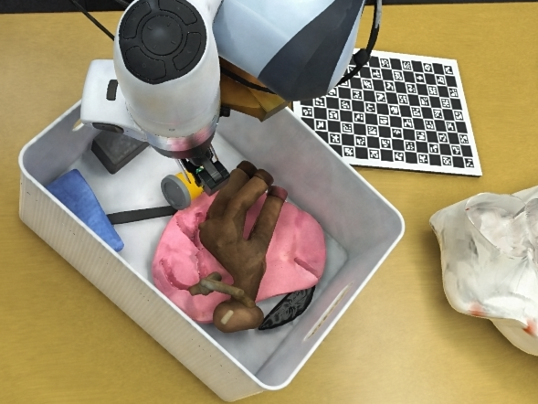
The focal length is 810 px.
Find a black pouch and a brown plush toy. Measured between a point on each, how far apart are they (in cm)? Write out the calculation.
Black pouch: pixel (296, 299), depth ≈ 108.1 cm
Brown plush toy: pixel (230, 217), depth ≈ 102.2 cm
Gap in the image plane ≈ 13.5 cm
Depth gap = 108.1 - 102.2 = 5.9 cm
Distance = √(gap in the image plane² + depth gap²) = √(13.5² + 5.9²) = 14.7 cm
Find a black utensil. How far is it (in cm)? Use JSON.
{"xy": [166, 211], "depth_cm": 105.9}
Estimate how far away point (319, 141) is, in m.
1.009
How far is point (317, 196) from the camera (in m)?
1.095
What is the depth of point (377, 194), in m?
1.015
